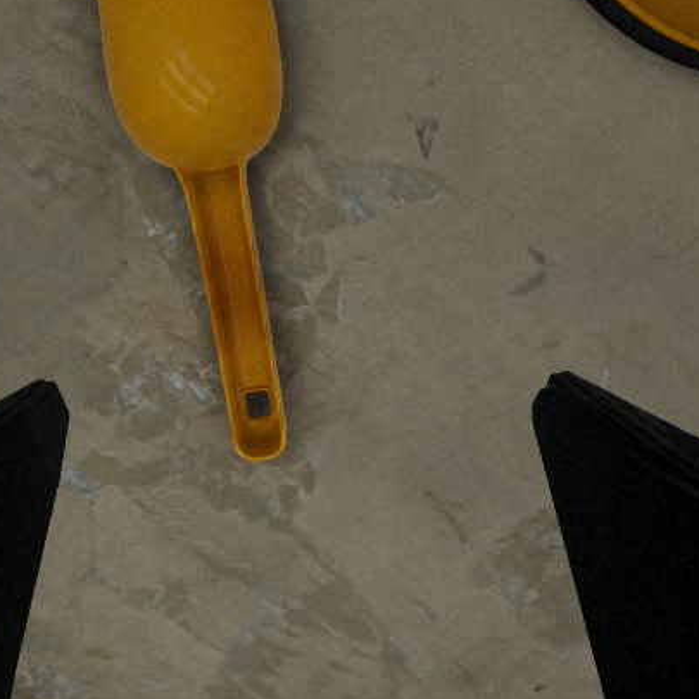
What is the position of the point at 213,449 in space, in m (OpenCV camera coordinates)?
(-0.059, 0.043, 0.358)

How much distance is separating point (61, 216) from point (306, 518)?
16.7 centimetres

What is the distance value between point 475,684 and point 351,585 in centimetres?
8.6

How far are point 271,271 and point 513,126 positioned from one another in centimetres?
10.5

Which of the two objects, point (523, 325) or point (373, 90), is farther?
point (523, 325)

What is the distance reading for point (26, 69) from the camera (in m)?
0.291

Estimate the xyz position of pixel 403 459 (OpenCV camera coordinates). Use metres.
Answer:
(0.023, 0.048, 0.365)

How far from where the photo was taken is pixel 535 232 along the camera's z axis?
0.329 meters

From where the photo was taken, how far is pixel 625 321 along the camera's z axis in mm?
346

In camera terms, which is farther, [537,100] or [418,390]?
[418,390]

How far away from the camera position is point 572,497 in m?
0.137

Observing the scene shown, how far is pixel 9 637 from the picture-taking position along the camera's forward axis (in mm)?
121

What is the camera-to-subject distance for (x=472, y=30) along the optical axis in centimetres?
29.8

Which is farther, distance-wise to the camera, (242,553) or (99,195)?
(242,553)

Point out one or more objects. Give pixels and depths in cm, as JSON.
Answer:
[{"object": "yellow scoop", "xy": [221, 95], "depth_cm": 25.7}]

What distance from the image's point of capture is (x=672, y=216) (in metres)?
0.330

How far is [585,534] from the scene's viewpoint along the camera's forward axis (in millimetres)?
132

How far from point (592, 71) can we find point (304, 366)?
0.508 feet
